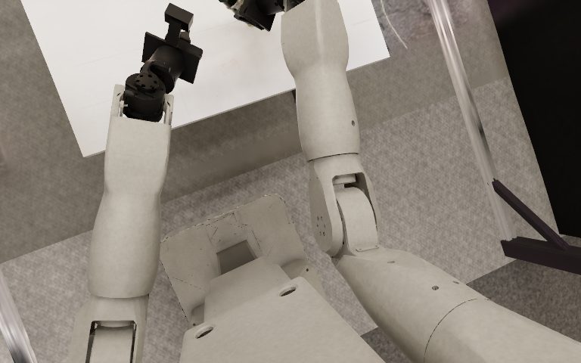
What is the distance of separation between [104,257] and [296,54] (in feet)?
1.482

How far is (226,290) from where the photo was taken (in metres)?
0.836

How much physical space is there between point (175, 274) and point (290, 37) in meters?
1.005

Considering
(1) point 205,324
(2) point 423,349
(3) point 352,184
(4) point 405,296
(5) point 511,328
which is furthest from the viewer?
(3) point 352,184

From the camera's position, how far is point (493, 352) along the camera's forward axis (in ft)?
1.112

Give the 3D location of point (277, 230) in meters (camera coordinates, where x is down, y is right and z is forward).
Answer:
(0.186, -0.051, 1.440)

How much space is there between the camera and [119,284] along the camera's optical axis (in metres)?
0.563

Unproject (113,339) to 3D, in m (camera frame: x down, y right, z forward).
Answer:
(0.241, -0.271, 0.576)

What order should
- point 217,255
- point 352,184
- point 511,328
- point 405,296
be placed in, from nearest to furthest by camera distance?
point 511,328
point 405,296
point 352,184
point 217,255

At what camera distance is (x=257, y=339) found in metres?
0.404

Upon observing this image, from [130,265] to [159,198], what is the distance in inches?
4.45

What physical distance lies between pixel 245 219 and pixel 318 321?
104.3cm

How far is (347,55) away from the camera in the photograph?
67.8 centimetres

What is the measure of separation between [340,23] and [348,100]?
147mm

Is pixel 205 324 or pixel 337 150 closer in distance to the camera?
pixel 205 324

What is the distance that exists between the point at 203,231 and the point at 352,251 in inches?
35.35

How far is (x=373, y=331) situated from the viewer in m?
1.786

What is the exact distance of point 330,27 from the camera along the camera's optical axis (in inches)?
25.44

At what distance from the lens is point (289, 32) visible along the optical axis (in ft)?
2.189

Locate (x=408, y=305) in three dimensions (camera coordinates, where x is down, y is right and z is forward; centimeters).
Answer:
(14.4, 13.6, 43.7)

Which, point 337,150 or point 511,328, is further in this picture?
point 337,150

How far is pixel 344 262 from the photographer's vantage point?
0.590 meters

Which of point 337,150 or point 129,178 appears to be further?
point 337,150
